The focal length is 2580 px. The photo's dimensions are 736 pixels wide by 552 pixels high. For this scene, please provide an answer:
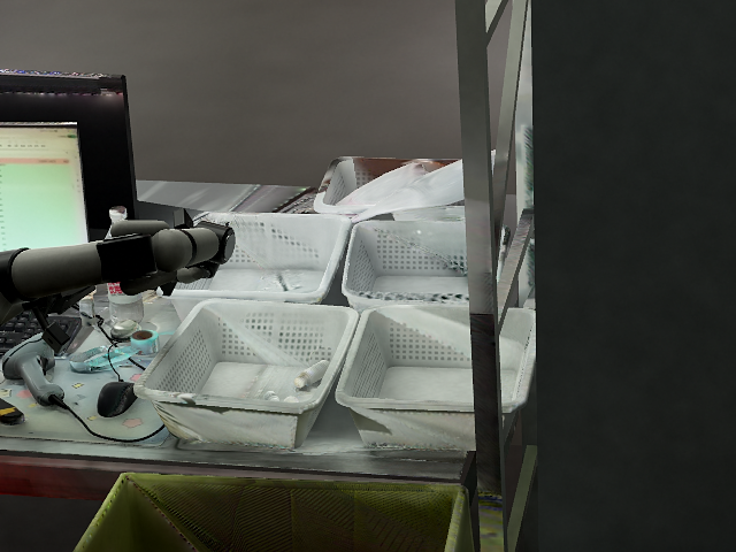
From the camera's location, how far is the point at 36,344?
4622 mm

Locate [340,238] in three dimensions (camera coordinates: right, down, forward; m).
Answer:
(-0.051, -0.071, 4.880)

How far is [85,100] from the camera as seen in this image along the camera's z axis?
4.886 m

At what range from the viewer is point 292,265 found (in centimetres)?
501.5

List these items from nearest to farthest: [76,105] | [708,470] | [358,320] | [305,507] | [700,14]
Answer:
1. [700,14]
2. [708,470]
3. [305,507]
4. [358,320]
5. [76,105]

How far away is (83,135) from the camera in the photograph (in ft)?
16.144

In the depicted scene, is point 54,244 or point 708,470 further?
point 54,244

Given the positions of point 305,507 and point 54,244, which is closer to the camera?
point 305,507

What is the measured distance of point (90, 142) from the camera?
4924 mm

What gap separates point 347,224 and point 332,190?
0.236m

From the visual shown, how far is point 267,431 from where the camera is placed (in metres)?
4.340

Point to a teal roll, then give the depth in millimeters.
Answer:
(150,339), 4704 millimeters

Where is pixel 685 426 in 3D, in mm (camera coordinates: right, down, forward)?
(465, 219, 3780)

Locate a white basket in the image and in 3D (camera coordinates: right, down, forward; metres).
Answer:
(237,352), at (-0.235, 0.138, 4.652)

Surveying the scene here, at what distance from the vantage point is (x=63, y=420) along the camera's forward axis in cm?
448.2

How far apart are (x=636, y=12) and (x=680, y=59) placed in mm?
90

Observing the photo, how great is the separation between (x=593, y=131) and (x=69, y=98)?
155.6 centimetres

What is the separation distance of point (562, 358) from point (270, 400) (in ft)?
2.251

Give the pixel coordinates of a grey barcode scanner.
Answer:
[22,355]

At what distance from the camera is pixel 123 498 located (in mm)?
4283
